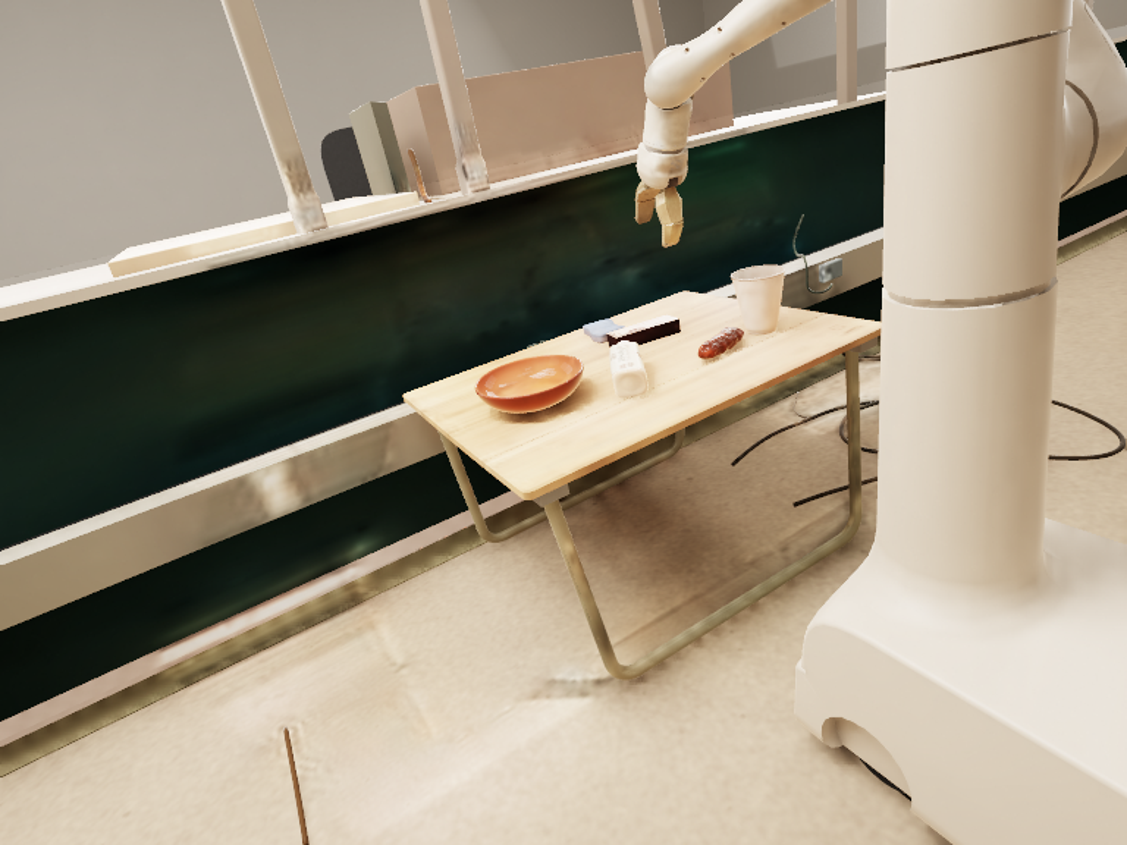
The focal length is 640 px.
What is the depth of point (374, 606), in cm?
146.8
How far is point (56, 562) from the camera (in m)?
1.150
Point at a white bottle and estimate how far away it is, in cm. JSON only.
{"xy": [630, 367], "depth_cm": 111.8}
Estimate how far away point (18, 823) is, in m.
1.106
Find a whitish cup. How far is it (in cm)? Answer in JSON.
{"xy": [757, 314], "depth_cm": 126.5}
